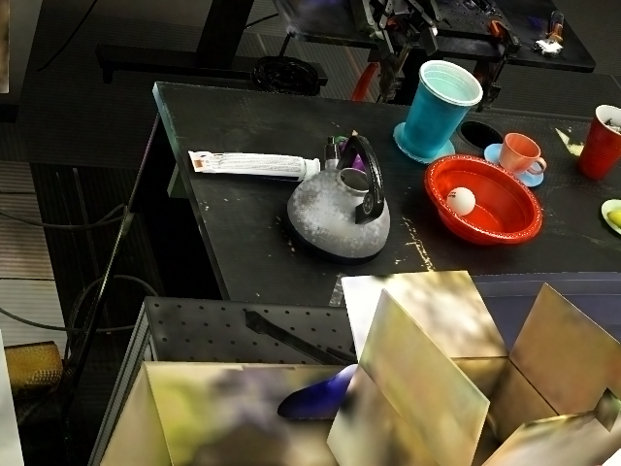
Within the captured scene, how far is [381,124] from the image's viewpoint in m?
1.99

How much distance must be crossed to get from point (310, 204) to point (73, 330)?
95.4 cm

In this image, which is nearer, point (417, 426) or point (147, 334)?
point (417, 426)

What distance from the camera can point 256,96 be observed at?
76.18 inches

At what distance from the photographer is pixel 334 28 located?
2.14 meters

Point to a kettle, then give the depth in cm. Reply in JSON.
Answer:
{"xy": [316, 216], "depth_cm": 167.3}

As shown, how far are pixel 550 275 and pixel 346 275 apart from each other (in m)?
0.26

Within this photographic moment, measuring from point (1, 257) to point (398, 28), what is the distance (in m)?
0.94

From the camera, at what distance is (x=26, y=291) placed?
8.356 ft

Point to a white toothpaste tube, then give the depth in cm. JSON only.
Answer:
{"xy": [243, 165], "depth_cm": 175.9}

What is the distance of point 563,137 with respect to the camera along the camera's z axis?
2.14 metres

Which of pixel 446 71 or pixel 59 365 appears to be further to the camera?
pixel 59 365

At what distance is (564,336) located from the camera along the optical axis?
3.669 feet

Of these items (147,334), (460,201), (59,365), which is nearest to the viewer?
(147,334)

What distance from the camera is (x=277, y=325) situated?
4.788 ft

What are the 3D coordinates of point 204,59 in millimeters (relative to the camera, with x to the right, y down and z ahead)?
(-256, -417, 3166)

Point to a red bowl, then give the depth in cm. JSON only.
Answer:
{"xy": [492, 219], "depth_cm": 189.3}

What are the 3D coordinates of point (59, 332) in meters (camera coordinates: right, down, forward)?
(-0.476, 0.189, 2.495)

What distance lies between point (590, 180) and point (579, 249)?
19.6 cm

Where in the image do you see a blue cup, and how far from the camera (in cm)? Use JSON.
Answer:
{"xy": [450, 84], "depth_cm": 194.6}

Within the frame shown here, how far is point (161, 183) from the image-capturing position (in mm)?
1995
